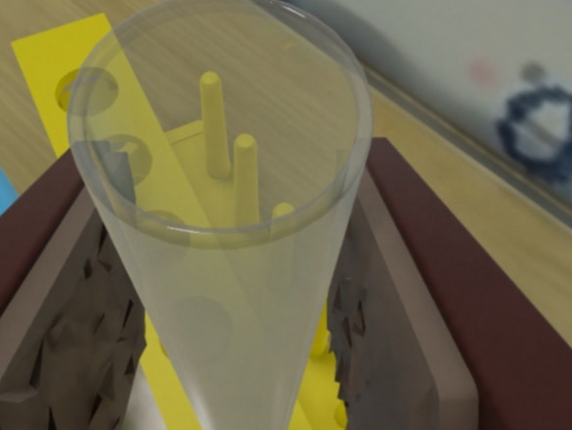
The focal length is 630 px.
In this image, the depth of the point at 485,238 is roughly 29.4 centimeters.
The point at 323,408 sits 24.9 centimeters from the camera.
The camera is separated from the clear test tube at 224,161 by 6.3 centimeters.
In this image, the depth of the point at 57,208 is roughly 4.9 centimeters.
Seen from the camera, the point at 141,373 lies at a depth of 25.8 centimeters.
